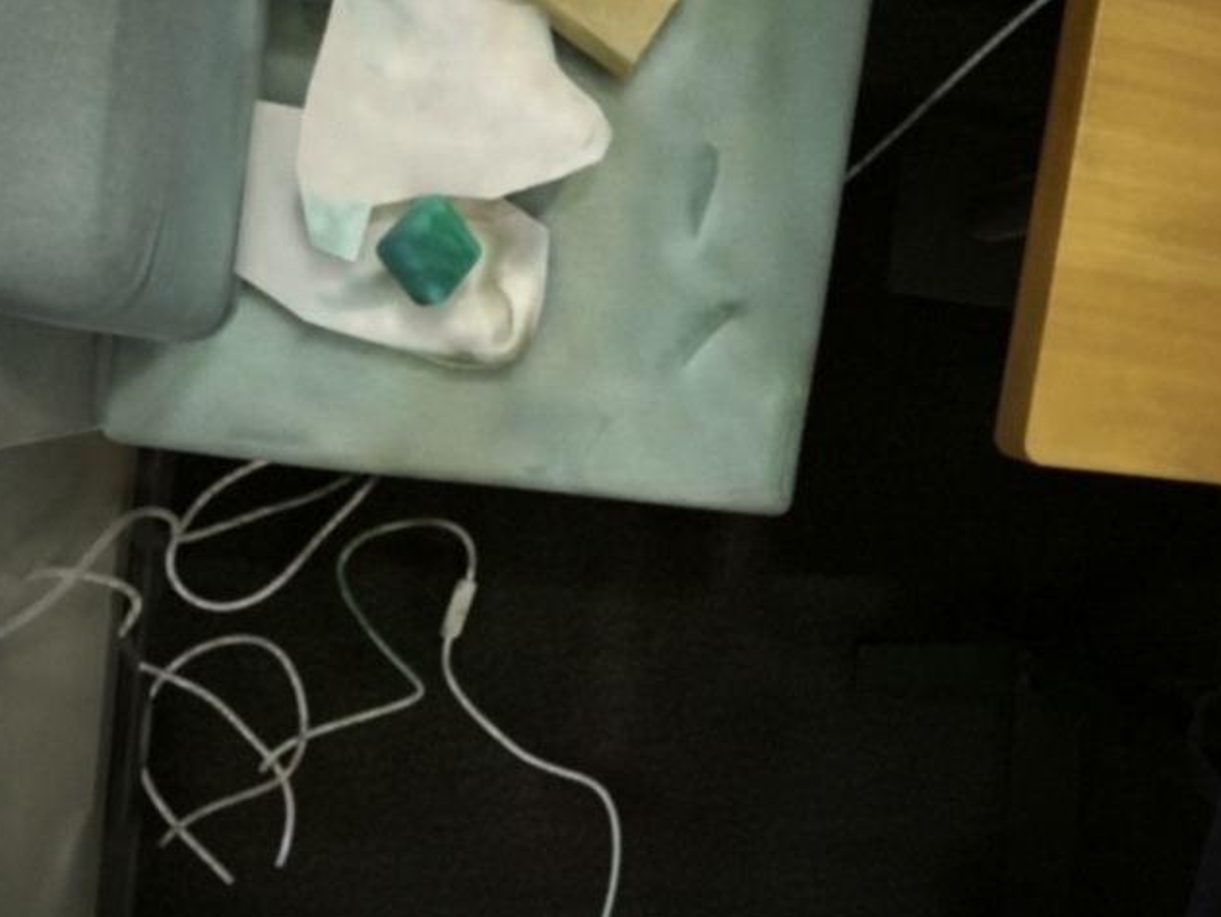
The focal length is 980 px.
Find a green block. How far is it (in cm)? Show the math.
Position in the image: (421, 239)
Edges: (401, 215), (459, 285)
Span in the image = sqrt((459 - 401)**2 + (285 - 215)**2) = 91 px
True span ~ 6.0 cm
Distance from the camera = focal length * true span / span in the image = 980 * 6.0 / 91 = 64.6 cm
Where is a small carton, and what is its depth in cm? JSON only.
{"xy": [597, 10], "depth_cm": 72.4}
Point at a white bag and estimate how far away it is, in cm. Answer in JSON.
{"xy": [473, 61], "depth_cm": 68.9}
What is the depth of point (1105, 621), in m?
1.436
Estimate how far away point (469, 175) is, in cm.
70.6
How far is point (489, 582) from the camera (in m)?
1.263
